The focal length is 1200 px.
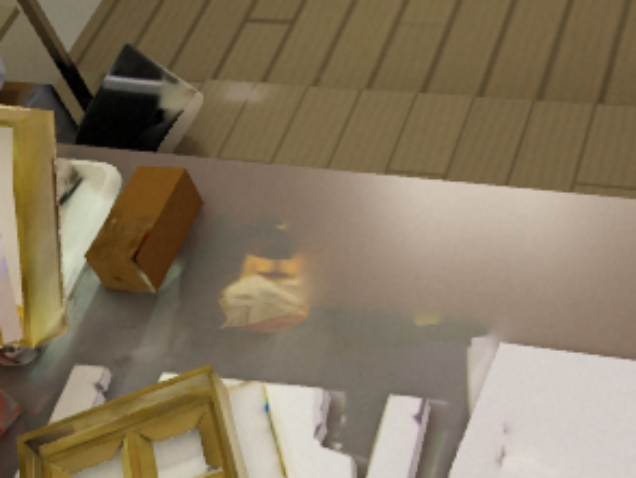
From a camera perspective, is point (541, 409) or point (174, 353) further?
point (174, 353)

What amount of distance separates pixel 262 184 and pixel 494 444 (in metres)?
0.58

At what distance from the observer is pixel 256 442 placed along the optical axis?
150.0cm

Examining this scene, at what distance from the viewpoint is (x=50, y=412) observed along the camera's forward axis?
1.65 meters

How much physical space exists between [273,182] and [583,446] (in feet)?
2.14

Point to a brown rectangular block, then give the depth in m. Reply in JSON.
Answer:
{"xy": [154, 208], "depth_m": 1.722}

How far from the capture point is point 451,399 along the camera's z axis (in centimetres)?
148.6

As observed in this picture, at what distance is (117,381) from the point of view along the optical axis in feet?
5.41

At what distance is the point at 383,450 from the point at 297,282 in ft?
1.05

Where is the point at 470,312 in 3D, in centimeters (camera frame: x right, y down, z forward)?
(19.9, 9.6, 155.9)

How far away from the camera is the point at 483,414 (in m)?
1.45

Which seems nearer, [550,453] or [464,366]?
[550,453]

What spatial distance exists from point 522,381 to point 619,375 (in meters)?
0.12

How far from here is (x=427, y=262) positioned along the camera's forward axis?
163.1 cm

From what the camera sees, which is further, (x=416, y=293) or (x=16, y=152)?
(x=416, y=293)

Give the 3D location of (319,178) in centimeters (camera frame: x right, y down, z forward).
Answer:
(0.2, -9.0, 178.6)

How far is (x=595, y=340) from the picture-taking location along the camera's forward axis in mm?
1480

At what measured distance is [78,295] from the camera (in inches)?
69.65
